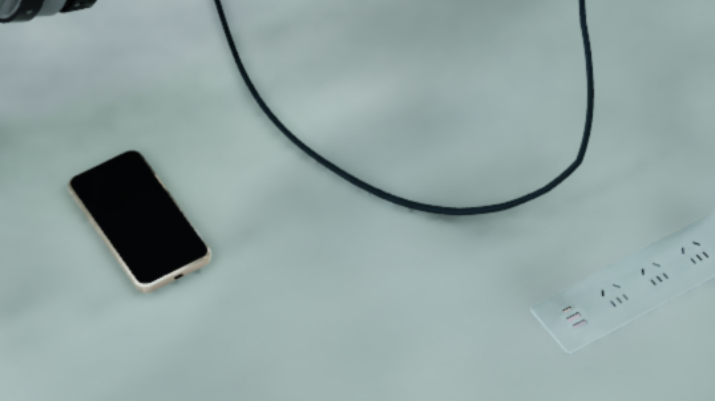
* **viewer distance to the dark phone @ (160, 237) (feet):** 10.0
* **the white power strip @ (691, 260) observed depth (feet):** 9.8
